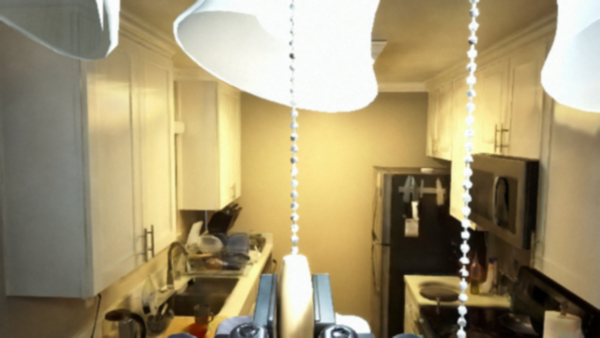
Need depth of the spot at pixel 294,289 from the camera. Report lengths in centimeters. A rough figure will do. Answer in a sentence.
From the lens, the spot at pixel 294,289 is about 15 centimeters away.
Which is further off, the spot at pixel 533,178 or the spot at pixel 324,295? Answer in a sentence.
Comparing the spot at pixel 324,295 and the spot at pixel 533,178, the more distant object is the spot at pixel 533,178.
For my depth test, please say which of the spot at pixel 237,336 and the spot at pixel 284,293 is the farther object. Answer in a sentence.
Comparing the spot at pixel 284,293 and the spot at pixel 237,336, the more distant object is the spot at pixel 284,293.
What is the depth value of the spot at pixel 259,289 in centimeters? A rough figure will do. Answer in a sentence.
As far as I can tell, the spot at pixel 259,289 is 16 centimeters from the camera.
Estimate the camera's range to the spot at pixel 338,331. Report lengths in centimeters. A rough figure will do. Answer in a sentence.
As far as I can tell, the spot at pixel 338,331 is 13 centimeters from the camera.
